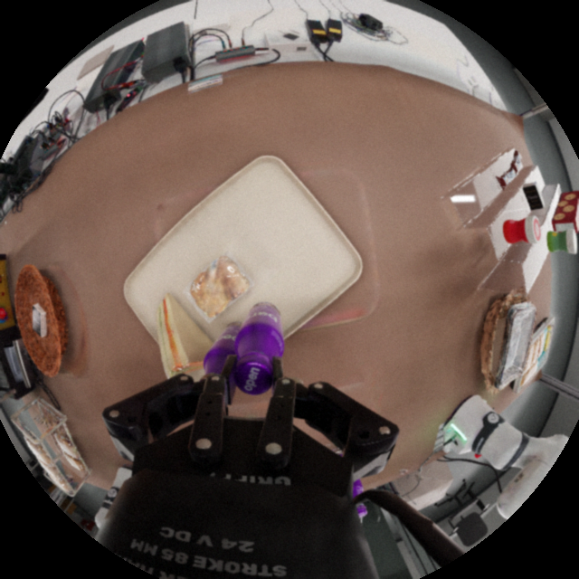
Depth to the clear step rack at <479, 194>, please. 13.4 inches
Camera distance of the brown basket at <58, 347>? 11.0 inches
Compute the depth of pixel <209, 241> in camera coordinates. 13.5 inches
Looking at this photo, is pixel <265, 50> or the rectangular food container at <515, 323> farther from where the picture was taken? The rectangular food container at <515, 323>
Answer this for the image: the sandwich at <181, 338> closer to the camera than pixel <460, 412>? Yes
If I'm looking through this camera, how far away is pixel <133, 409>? 2.8 inches
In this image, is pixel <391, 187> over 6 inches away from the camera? Yes
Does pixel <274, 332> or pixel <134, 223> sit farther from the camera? Pixel <134, 223>
